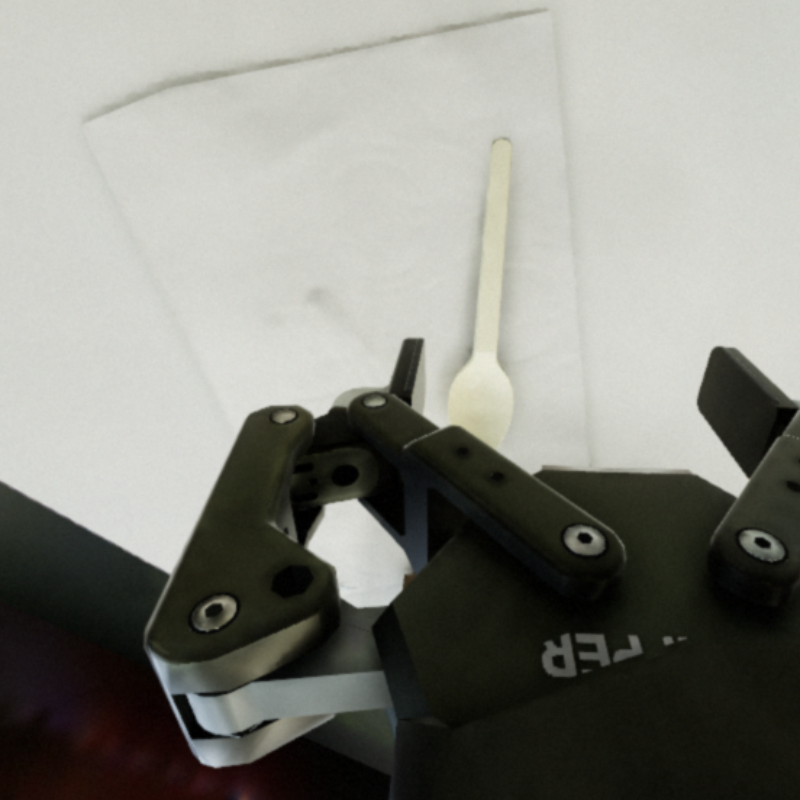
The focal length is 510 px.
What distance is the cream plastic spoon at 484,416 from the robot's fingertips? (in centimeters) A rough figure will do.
10 centimeters from the fingertips.
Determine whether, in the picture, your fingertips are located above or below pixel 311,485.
In the picture, the fingertips are above pixel 311,485.
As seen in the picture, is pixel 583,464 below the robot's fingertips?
Yes.
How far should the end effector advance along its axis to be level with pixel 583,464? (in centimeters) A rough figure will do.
Pixel 583,464 is 7 centimeters ahead.
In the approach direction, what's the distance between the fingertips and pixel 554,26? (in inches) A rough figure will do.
Close to 3 inches.
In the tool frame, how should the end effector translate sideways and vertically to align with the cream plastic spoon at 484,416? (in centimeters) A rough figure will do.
Go 2 centimeters left and 7 centimeters down.
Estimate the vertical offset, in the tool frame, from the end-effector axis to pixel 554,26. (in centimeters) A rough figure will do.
The gripper should go 10 centimeters up.
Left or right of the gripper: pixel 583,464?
Easy: right.
